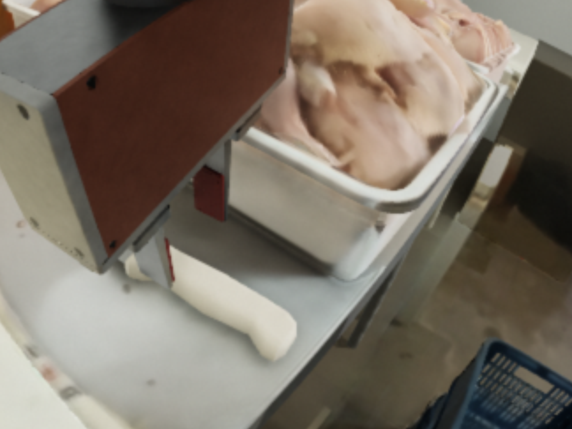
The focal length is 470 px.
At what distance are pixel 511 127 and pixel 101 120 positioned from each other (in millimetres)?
2013

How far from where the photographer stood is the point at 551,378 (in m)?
0.92

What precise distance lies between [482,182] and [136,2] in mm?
2096

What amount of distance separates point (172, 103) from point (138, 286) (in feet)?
0.60

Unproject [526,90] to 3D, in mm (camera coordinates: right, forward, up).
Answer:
(998, 1734, 488)

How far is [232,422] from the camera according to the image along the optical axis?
0.25 m

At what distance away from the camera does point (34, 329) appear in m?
0.26

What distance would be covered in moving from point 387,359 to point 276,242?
47.14 inches

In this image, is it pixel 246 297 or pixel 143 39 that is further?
pixel 246 297

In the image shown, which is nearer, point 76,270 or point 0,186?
point 76,270

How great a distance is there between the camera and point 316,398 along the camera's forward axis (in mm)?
1278

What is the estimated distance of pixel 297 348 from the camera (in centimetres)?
30.1

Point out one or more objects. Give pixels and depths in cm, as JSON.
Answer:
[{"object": "raw poultry", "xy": [436, 83], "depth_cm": 36.8}, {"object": "white handled knife", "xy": [226, 304], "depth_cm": 29.2}]

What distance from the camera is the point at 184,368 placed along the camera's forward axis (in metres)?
0.27

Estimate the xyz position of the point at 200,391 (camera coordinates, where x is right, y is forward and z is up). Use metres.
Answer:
(-0.048, 0.260, -0.103)

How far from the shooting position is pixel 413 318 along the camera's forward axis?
1609 mm

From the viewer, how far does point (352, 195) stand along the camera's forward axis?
0.29 metres

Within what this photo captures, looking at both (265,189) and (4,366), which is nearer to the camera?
(4,366)
